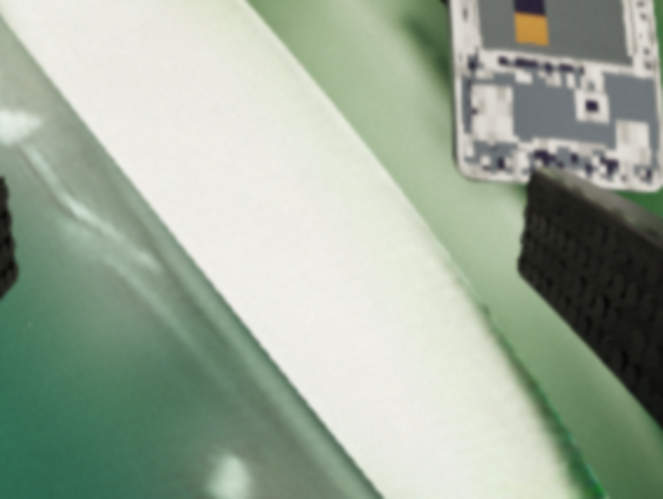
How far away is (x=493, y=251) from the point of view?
0.24m

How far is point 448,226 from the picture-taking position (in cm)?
24.1

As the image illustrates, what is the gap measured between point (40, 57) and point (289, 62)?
72 mm

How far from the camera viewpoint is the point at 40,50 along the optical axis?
183mm

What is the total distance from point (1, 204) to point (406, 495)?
0.458ft

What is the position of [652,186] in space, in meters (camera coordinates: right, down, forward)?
(0.112, -0.025, 0.222)

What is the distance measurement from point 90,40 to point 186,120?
38mm

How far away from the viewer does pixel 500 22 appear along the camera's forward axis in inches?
8.71

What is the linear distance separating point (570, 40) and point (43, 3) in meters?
0.17

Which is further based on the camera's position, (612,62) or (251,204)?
(612,62)

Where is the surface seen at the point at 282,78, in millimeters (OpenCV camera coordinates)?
(-13, -49, 190)

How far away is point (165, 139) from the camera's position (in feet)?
0.61

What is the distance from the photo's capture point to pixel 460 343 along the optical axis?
193mm

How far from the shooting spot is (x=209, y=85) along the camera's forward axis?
18.7 cm

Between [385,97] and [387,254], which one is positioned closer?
[387,254]

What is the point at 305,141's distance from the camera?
190 millimetres

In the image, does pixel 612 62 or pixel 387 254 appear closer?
pixel 387 254
